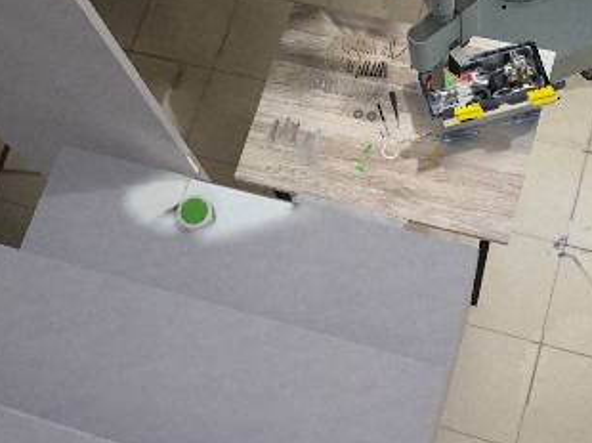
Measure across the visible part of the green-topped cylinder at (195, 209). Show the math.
Physical size ≈ 7.4 cm
Opposite edges: (195, 194), (195, 231)
Size in pixels = 231 - 194 = 37 px
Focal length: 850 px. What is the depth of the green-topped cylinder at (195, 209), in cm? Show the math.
Depth = focal length × physical size / size in pixels = 850 × 7.4 / 37 = 170.0 cm
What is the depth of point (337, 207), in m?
1.767
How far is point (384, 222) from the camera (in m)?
1.759
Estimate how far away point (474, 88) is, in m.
1.786
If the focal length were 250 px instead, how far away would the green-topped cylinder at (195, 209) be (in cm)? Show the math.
Depth = focal length × physical size / size in pixels = 250 × 7.4 / 37 = 50.0 cm
